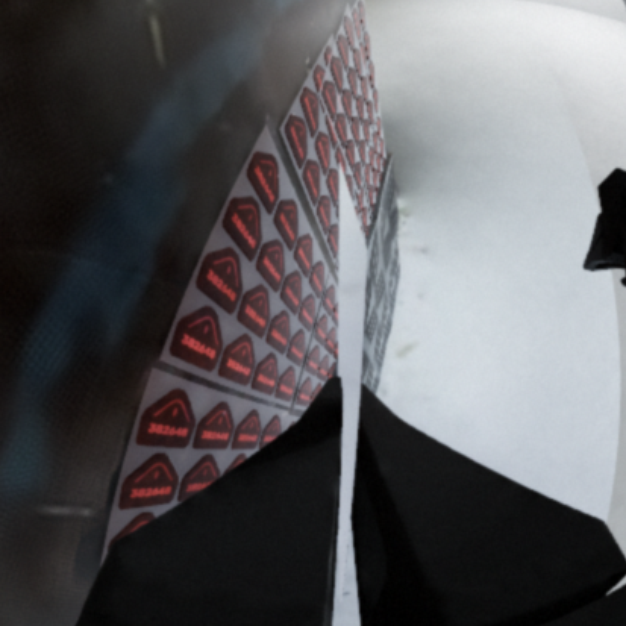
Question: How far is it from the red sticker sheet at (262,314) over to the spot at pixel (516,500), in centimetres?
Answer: 17.6 cm

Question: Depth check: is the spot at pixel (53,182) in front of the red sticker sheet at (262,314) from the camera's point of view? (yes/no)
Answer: yes

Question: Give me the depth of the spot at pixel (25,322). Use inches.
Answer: 2.8 in

